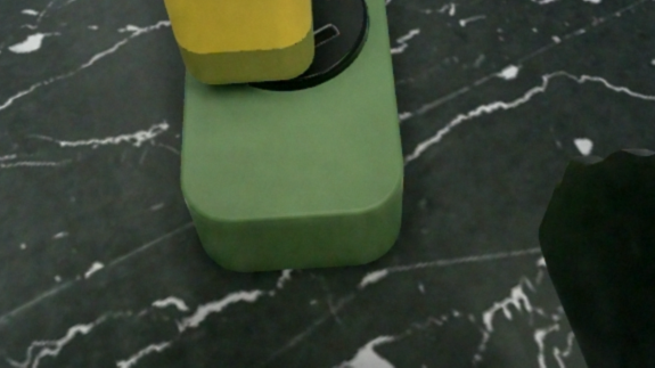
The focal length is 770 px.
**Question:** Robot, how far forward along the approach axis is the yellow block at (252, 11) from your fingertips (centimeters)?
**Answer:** about 4.8 centimeters

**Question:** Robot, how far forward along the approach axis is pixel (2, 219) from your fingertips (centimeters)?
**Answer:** about 5.9 centimeters

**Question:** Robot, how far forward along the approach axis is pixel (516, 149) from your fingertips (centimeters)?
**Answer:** about 7.3 centimeters

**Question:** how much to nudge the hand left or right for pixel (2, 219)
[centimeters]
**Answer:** 7.1 centimeters to the left

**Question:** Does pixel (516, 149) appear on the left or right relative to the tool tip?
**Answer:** right

